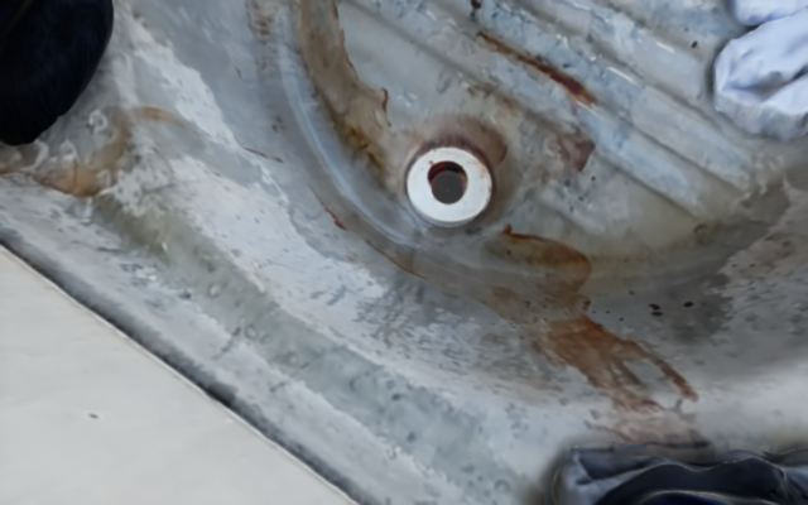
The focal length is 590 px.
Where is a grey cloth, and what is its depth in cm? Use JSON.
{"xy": [611, 481], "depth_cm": 26.2}
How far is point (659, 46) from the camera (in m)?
0.40
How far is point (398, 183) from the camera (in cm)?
46.0
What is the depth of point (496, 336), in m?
0.37
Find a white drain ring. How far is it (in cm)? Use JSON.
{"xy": [418, 186], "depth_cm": 45.9}
